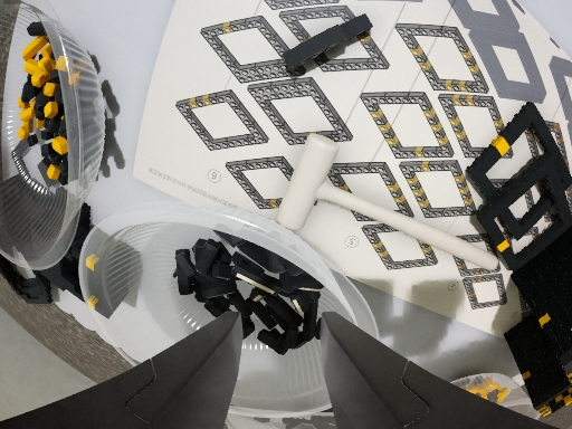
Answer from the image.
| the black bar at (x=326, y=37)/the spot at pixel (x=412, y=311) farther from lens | the spot at pixel (x=412, y=311) |
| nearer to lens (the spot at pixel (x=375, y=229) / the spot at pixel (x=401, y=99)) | the spot at pixel (x=401, y=99) |
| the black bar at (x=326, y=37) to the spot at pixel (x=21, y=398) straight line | 62 centimetres |
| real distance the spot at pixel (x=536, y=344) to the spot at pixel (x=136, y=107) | 32 centimetres |
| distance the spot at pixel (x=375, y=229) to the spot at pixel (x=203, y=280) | 11 centimetres |
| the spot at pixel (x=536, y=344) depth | 14 centimetres |
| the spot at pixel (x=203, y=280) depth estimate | 17 centimetres |
